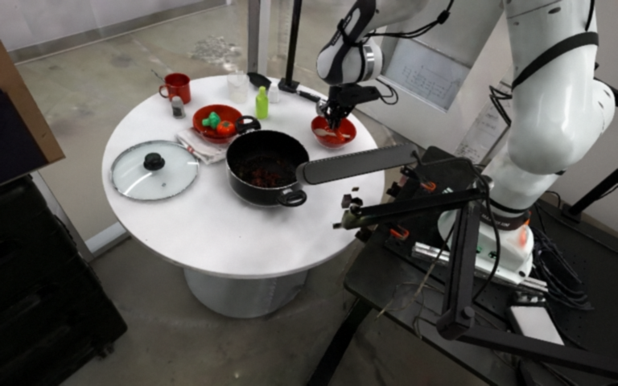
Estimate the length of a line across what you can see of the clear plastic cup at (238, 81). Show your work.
True size ≈ 11.8 cm
Endpoints: (238, 70), (238, 102)
Size in pixels = 102 − 70 = 32 px
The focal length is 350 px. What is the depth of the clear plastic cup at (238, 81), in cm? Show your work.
Depth = focal length × true size / size in pixels = 350 × 11.8 / 32 = 129.1 cm
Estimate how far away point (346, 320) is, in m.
1.41
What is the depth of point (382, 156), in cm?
46.1
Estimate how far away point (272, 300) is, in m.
1.58
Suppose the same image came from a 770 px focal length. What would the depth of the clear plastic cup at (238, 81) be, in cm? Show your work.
Depth = focal length × true size / size in pixels = 770 × 11.8 / 32 = 283.9 cm
